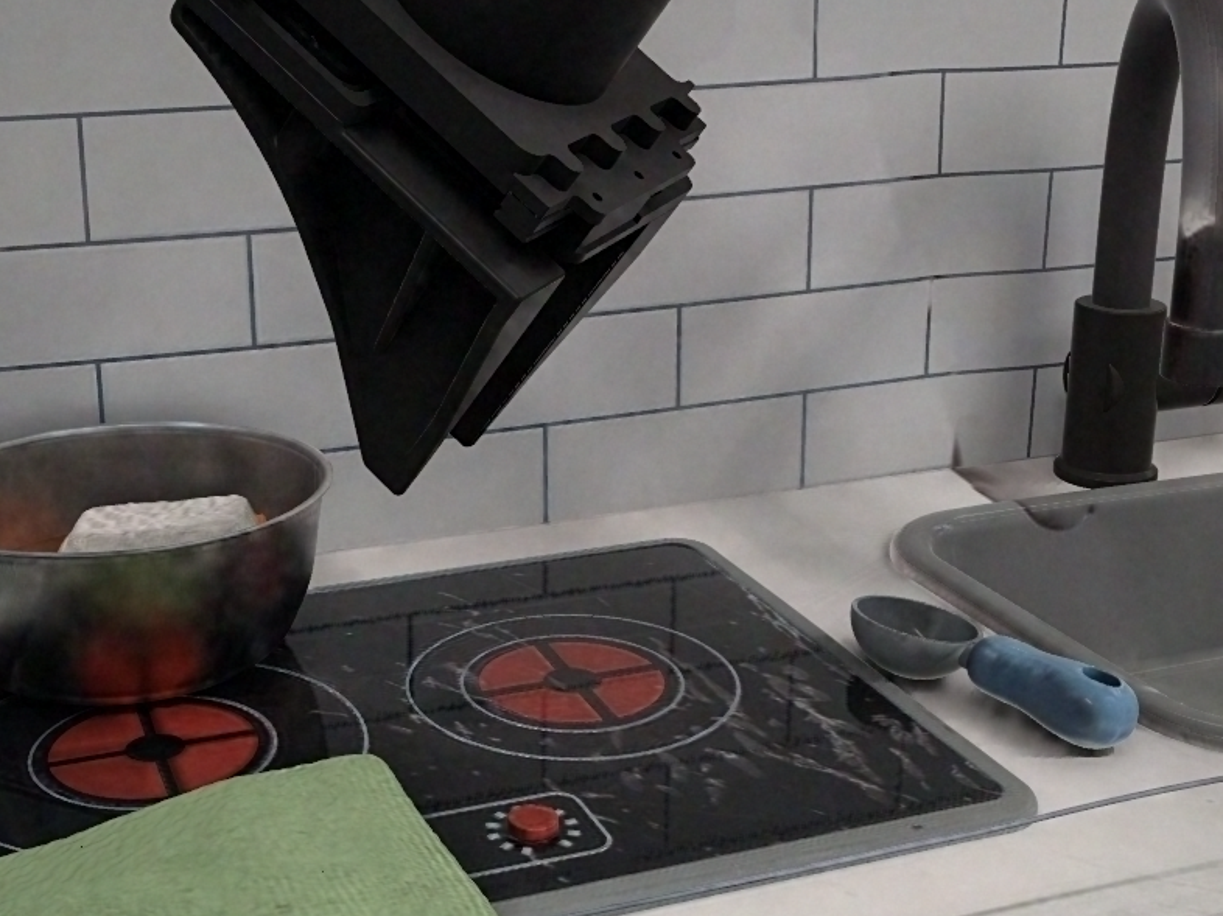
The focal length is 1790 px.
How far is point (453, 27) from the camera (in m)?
0.36
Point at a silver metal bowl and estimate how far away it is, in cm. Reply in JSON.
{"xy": [131, 597], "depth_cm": 45.6}
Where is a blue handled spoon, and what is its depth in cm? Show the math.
Position in the image: (942, 635)
Opposite edges: (849, 613), (1135, 725)
Apparent span = sqrt((1135 - 849)^2 + (725 - 613)^2) = 307 px
Real span ≈ 8.1 cm
Distance = focal length * real span / apparent span = 1790 * 8.1 / 307 = 47.2 cm
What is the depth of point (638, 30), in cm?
36.9
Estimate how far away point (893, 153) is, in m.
0.64
